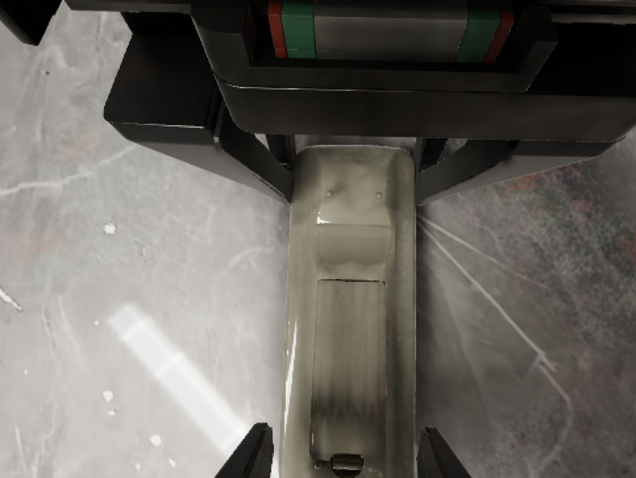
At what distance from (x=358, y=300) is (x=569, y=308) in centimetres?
9.5

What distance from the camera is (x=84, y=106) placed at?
0.16 metres

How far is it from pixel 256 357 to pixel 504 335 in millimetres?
105

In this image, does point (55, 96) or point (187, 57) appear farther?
point (55, 96)

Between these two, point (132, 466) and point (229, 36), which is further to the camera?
point (132, 466)

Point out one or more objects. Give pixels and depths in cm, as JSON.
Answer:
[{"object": "beige remote control", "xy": [344, 207], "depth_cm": 12.0}]

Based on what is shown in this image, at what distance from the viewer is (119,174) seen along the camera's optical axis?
156 millimetres

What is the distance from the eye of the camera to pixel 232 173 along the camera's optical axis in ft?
0.29

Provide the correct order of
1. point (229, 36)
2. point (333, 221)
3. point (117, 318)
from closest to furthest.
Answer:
point (229, 36), point (333, 221), point (117, 318)

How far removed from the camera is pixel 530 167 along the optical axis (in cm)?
6.9

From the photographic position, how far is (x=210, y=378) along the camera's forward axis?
139mm

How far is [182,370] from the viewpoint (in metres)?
0.14

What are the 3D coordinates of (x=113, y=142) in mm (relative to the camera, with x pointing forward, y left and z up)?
(158, 90, 42)

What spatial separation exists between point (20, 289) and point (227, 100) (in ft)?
0.51

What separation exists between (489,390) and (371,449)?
0.06 metres

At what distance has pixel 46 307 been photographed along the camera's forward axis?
149 millimetres

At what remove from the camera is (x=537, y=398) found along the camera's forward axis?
12.6cm

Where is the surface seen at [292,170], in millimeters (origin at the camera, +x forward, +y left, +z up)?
(131, 9, 26)
